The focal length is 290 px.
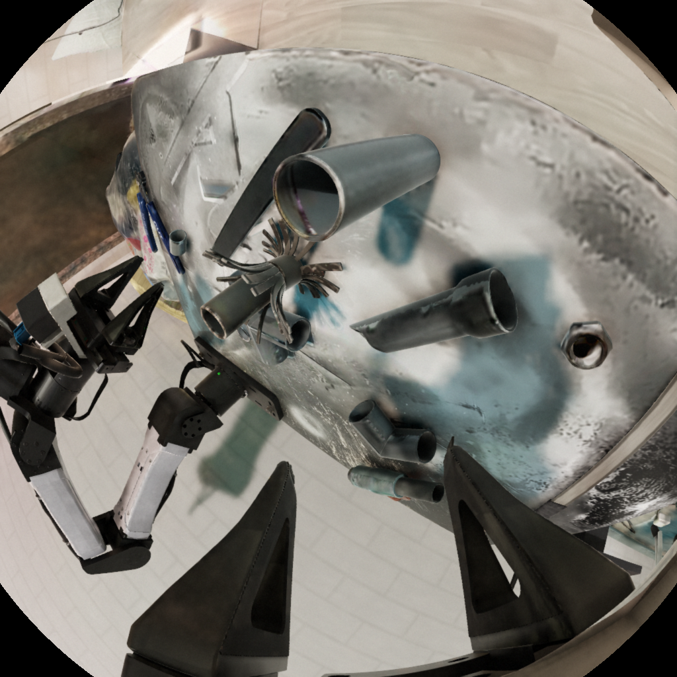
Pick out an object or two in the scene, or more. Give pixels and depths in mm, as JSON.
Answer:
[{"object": "small metal hexagonal fitting", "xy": [590, 340], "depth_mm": 94}, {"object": "grey elbow fitting", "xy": [396, 447], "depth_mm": 217}, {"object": "fringed grey pipe", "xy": [255, 295], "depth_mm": 122}]

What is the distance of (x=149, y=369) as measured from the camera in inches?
29.15

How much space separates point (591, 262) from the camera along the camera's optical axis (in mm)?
79

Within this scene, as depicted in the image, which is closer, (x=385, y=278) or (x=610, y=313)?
(x=610, y=313)

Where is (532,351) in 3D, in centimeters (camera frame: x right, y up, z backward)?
(9.7, -0.6, -12.1)

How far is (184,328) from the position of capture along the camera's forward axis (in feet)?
2.791

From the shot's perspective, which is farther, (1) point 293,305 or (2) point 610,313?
(1) point 293,305

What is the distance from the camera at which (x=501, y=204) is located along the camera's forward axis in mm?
92

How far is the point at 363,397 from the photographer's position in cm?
24.8

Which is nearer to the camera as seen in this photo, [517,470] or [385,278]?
[385,278]

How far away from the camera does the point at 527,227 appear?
90mm

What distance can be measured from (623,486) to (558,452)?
0.244 feet

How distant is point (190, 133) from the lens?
0.528ft

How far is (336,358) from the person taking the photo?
0.233 m

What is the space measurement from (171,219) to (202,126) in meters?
0.142

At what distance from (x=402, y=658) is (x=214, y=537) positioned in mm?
529

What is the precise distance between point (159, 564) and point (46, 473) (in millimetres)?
449

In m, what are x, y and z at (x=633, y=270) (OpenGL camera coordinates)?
(0.115, 0.026, -0.067)
